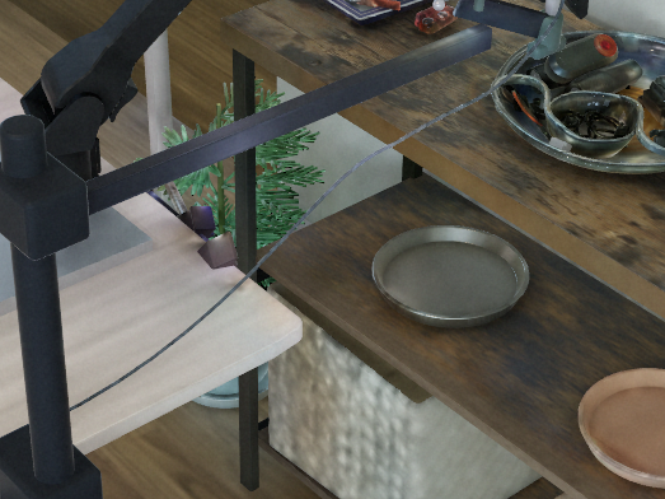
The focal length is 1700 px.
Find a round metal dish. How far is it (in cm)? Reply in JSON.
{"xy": [454, 294], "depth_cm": 218.7}
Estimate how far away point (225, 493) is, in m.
2.45
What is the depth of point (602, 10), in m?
2.10
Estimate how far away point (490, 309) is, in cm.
216.3
